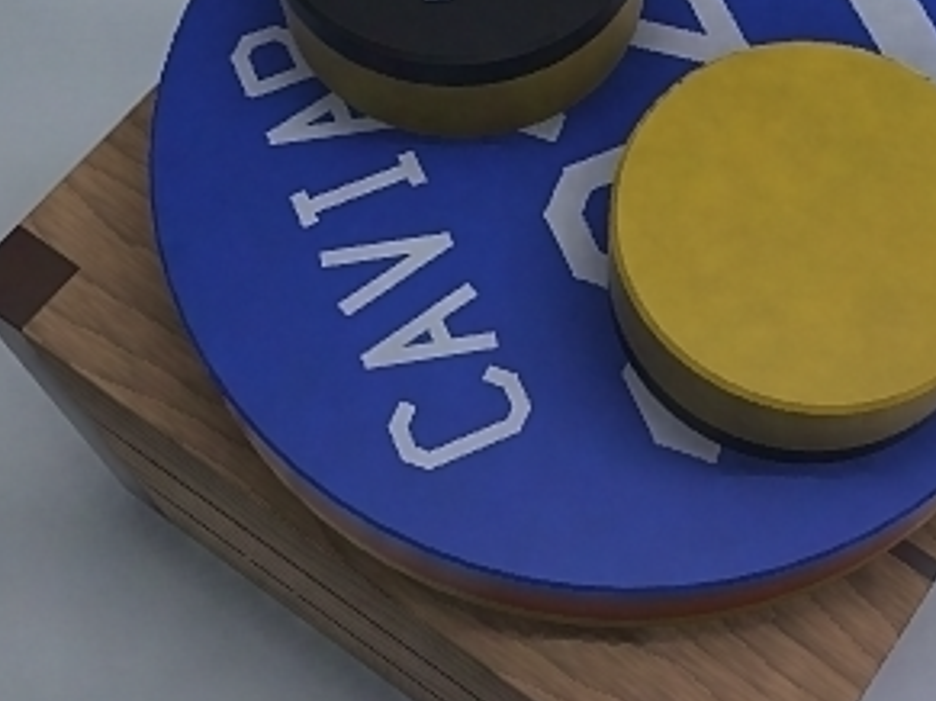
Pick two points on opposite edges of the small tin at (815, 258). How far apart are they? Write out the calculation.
True span ≈ 5.3 cm
Endpoints: (815, 41), (815, 463)
Span in the image = 463 − 41 = 422 px
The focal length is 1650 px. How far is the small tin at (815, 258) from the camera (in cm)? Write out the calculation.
Depth = focal length × true span / span in the image = 1650 × 5.3 / 422 = 20.7 cm
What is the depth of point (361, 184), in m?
0.218
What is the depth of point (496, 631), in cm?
21.5
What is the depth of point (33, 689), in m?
0.301
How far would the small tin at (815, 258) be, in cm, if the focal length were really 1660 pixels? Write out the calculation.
Depth = focal length × true span / span in the image = 1660 × 5.3 / 422 = 20.8 cm
